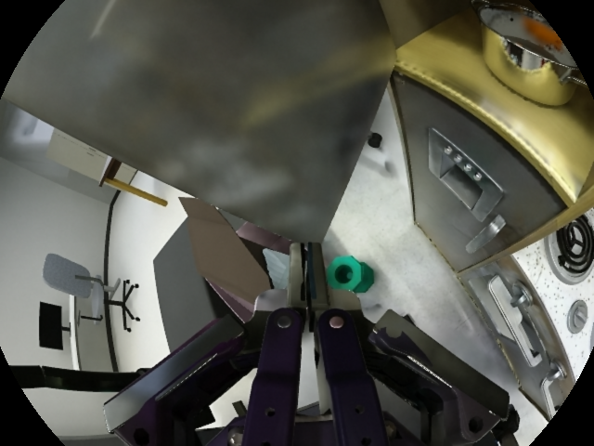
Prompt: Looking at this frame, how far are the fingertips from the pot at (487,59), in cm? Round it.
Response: It measures 27 cm.

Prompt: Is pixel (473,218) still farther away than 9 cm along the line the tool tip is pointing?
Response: yes

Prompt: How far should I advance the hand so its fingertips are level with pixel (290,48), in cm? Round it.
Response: Approx. 4 cm.

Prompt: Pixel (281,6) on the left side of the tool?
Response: yes

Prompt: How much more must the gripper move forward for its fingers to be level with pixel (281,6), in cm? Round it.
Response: Roughly 4 cm.

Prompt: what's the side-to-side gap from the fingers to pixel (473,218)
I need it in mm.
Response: About 304 mm right, I think.

